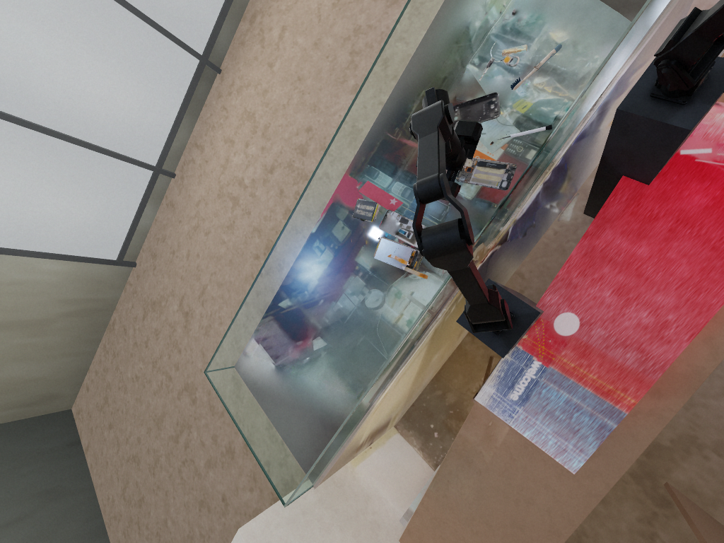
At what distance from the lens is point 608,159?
89.7 cm

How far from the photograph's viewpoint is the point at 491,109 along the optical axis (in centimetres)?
82.6

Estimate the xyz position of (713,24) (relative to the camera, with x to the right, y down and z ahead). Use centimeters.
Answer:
(53.8, -37.9, 47.7)

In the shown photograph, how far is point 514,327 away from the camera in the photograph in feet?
2.458

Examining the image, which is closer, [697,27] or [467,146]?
[697,27]

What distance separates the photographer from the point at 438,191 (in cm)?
47.5

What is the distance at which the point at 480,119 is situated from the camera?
0.839 meters

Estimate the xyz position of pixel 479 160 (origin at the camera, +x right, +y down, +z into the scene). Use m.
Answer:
(0.313, -0.296, 0.827)

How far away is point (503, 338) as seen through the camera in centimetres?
76.0

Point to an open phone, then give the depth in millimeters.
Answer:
[498, 171], 799 millimeters

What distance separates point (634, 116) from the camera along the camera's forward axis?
0.677m

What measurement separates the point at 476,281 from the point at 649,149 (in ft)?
1.987

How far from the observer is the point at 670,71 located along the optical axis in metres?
0.560

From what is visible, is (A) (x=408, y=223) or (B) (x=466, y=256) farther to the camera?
(A) (x=408, y=223)

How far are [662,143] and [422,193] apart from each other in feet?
2.133

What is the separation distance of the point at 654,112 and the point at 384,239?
26.21 inches

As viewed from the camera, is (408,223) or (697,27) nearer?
(697,27)

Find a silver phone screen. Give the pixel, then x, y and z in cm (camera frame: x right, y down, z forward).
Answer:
(397, 251), at (10.6, -6.0, 92.4)

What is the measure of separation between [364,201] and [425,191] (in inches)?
21.12
